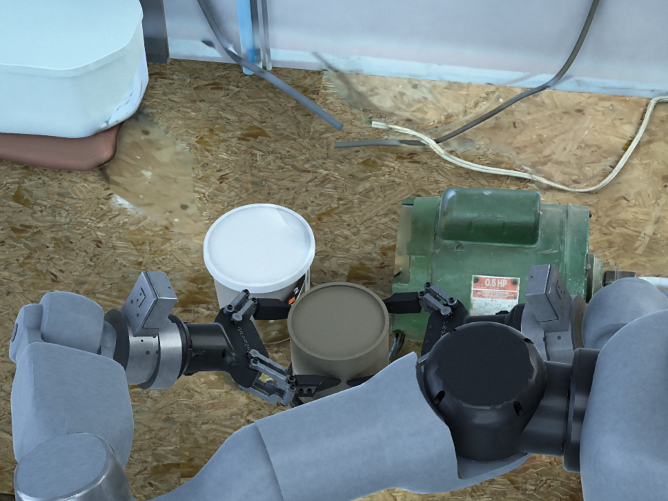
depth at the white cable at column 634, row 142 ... 2.56 m
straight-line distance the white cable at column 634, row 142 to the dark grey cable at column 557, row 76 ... 0.13 m
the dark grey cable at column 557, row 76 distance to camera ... 2.56 m
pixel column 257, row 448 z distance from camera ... 1.65 m
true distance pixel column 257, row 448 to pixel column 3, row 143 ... 1.06 m
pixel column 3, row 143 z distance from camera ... 2.59 m
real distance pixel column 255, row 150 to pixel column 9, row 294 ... 0.37 m
